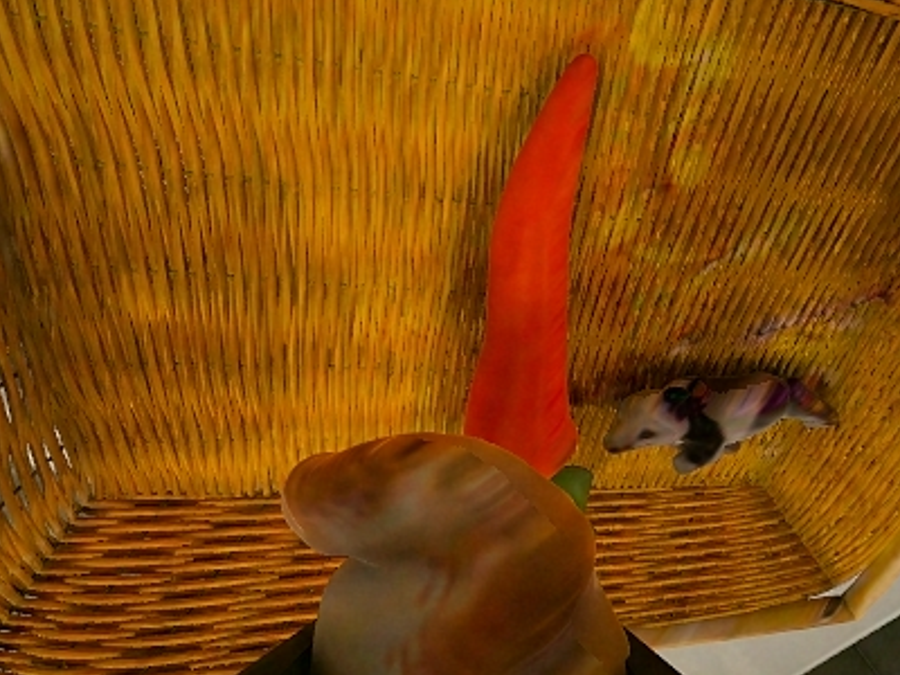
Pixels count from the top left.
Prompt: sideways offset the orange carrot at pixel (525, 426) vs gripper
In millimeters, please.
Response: right by 20 millimeters

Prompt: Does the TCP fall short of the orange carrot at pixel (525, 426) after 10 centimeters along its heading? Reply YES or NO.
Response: NO

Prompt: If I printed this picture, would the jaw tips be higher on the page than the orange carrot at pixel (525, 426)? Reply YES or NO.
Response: NO

